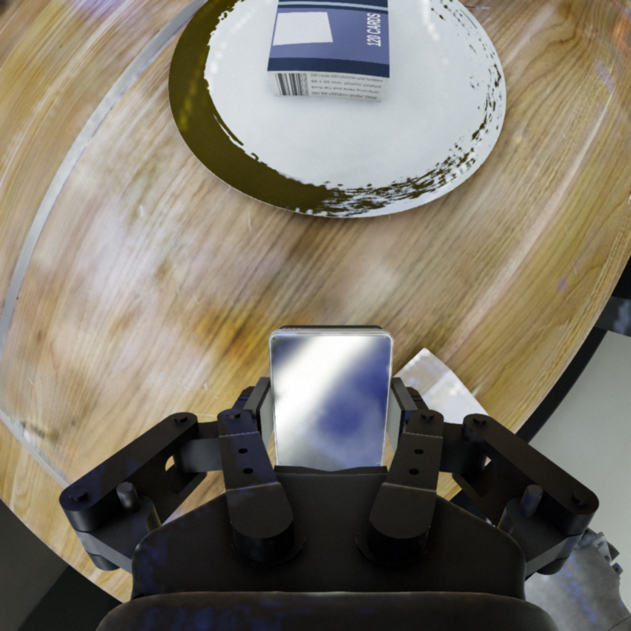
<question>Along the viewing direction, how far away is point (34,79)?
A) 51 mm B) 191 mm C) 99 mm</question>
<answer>B</answer>
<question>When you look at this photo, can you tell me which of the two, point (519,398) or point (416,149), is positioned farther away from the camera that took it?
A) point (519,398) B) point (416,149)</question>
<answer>A</answer>
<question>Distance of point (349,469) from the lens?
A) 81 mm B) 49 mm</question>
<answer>A</answer>
